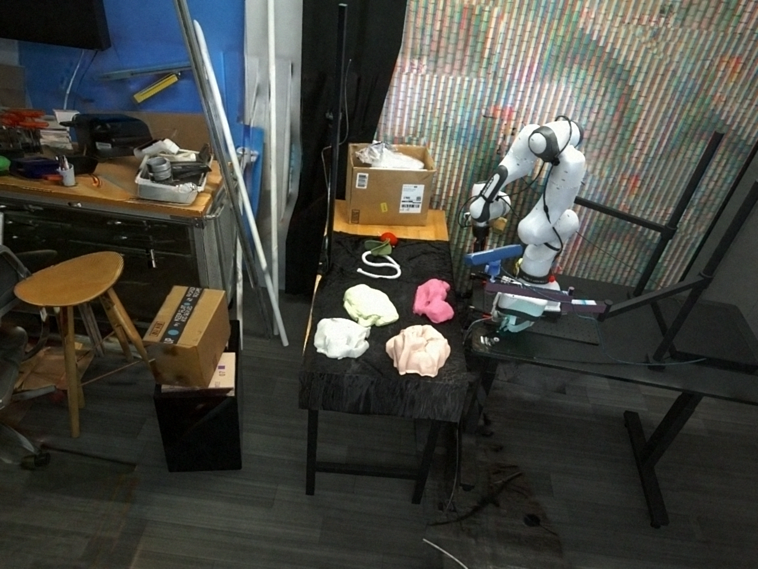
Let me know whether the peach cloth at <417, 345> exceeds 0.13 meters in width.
Yes
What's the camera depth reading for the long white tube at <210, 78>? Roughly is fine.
2.8 meters
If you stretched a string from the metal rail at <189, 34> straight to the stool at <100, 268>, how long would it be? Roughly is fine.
1.1 meters
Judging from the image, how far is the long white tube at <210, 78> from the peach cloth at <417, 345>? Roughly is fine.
1.8 meters
